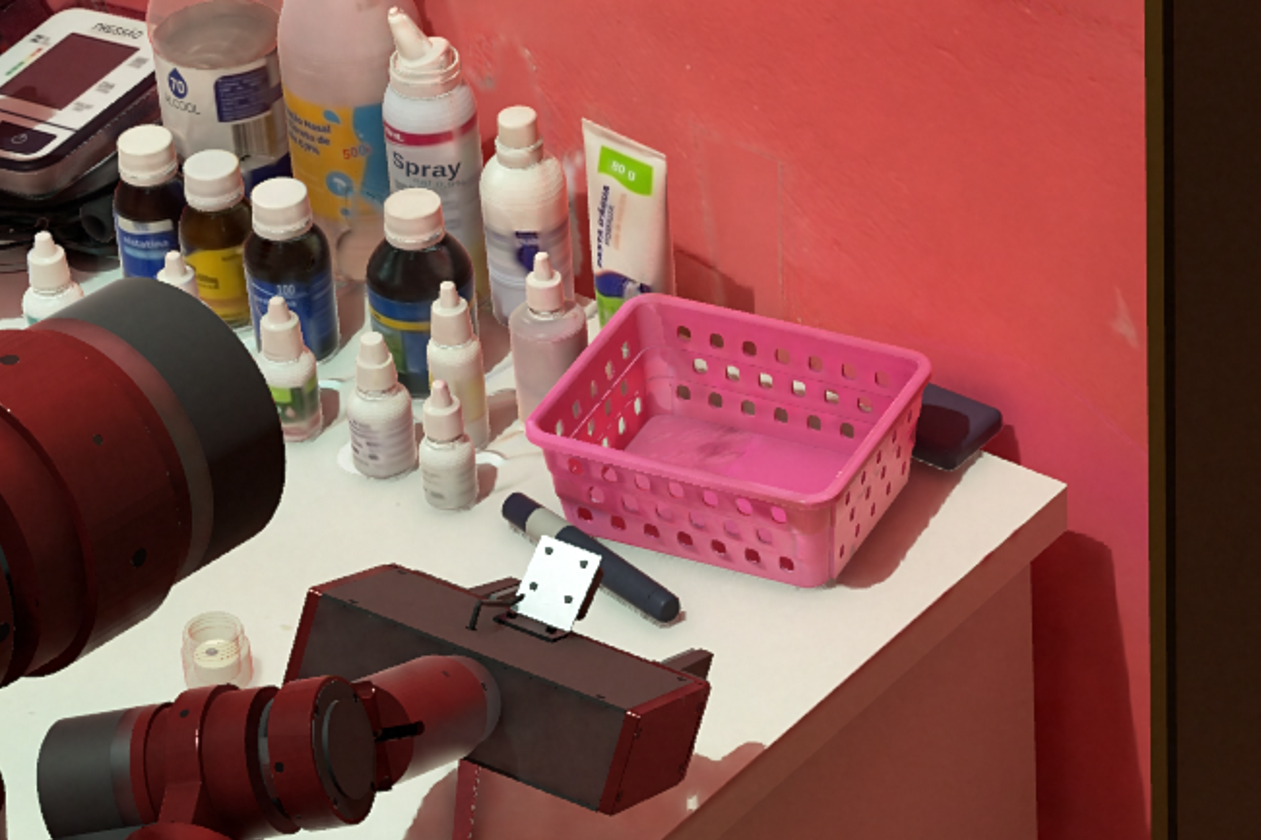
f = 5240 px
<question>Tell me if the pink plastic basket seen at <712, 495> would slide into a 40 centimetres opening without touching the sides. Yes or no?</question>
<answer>Yes.</answer>
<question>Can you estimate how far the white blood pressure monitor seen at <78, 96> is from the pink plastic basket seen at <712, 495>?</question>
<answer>43 centimetres.</answer>
